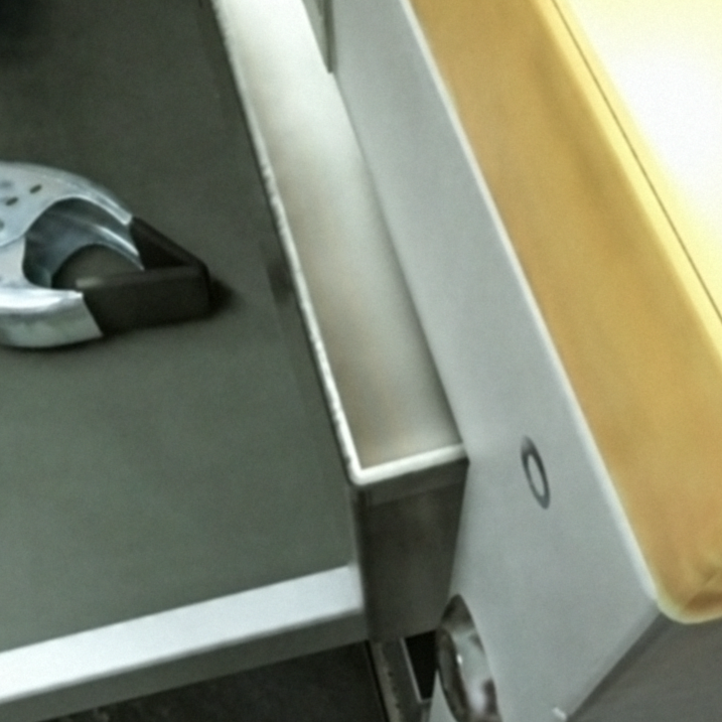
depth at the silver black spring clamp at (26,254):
0.301 m.
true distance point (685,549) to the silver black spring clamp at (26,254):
0.285 m.
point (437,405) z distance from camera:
0.108 m.
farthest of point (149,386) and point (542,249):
Point (149,386).
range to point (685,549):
0.051 m.
